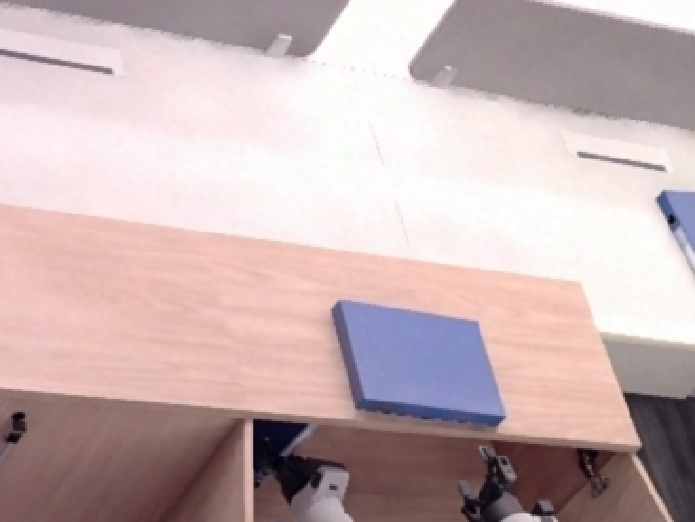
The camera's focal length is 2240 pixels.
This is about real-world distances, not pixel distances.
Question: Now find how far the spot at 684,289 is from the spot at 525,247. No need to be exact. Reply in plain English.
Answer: ~0.4m

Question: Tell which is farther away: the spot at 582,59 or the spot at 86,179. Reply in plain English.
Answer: I think the spot at 582,59.

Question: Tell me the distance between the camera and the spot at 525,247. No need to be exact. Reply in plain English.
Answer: Somewhere near 4.9m.

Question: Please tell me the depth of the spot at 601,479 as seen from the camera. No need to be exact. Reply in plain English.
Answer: Looks like 4.5m.

